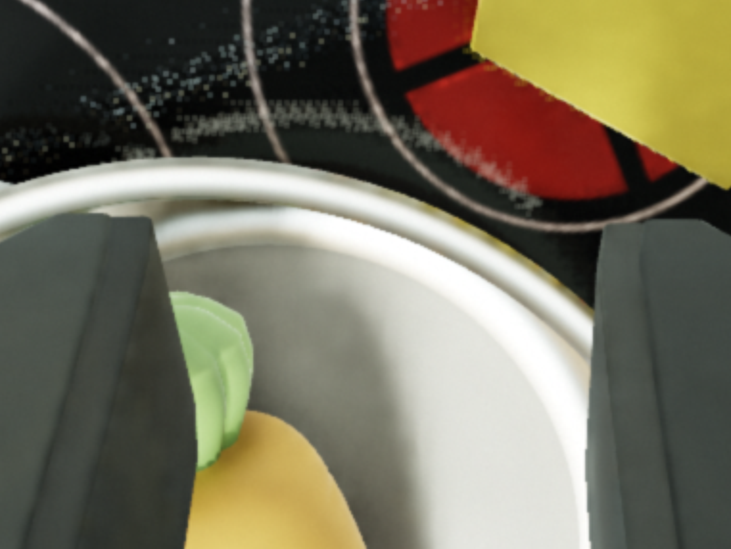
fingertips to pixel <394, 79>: 3.8 in.
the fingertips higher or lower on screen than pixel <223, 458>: Higher.
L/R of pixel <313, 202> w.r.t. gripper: Left.
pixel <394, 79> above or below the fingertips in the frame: Above.
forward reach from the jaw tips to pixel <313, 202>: 1.4 in.
